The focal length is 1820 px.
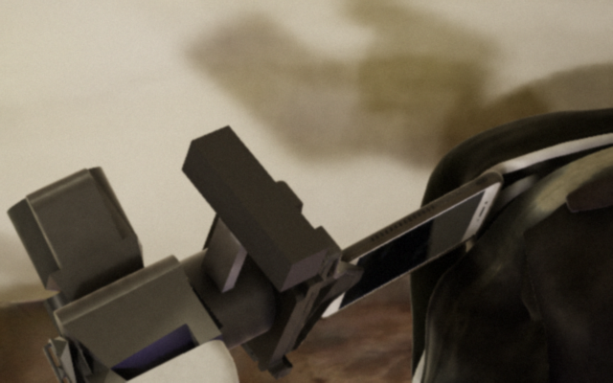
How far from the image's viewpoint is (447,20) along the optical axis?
1279 millimetres

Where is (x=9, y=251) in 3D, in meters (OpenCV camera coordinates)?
(-0.248, 0.050, 1.516)

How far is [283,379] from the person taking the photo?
1.489m

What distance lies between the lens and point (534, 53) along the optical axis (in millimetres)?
1318

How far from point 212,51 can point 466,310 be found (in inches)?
10.72

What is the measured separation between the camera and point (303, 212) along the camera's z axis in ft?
4.886

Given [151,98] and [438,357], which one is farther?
[151,98]

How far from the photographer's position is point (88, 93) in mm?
1329

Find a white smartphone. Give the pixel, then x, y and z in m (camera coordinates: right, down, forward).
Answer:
(439, 233), at (0.085, 0.027, 1.160)

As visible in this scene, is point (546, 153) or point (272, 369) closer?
point (272, 369)

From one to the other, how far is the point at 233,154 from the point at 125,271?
8.3 centimetres

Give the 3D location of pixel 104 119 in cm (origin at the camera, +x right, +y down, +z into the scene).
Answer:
(-15.0, -5.4, 135.8)

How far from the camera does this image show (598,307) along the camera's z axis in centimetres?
114.3

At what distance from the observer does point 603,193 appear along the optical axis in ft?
3.651

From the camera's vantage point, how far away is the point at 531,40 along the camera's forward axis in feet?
4.280

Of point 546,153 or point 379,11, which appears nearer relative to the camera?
point 546,153

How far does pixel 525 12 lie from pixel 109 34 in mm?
291

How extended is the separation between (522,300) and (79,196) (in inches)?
13.13
